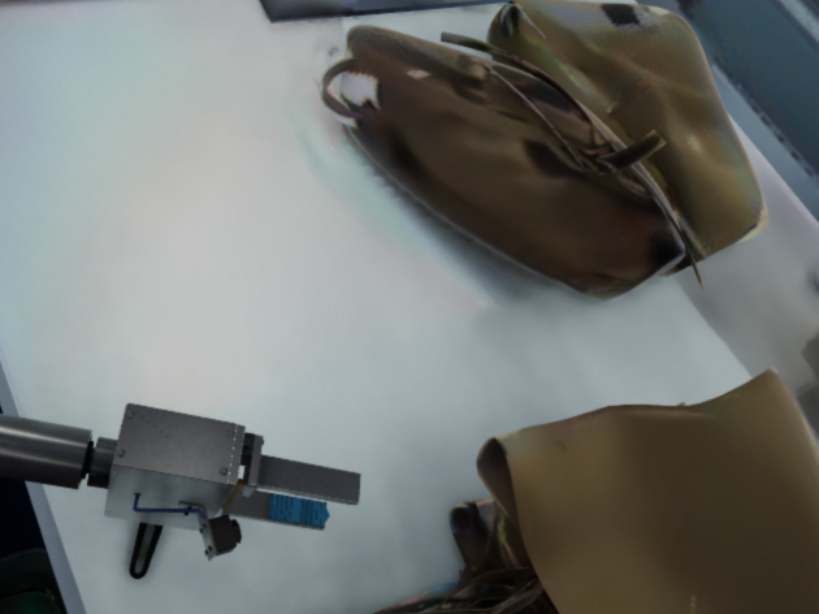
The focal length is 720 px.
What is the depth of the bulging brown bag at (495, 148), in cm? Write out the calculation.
True size ≈ 48.3 cm
Endpoints: (332, 62), (691, 252)
Size in the image = √((691 - 332)² + (252 - 62)²) = 406 px
Depth = focal length × true size / size in the image = 720 × 48.3 / 406 = 85.7 cm
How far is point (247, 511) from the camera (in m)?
0.590
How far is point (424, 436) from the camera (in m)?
0.759
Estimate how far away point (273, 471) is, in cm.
52.0
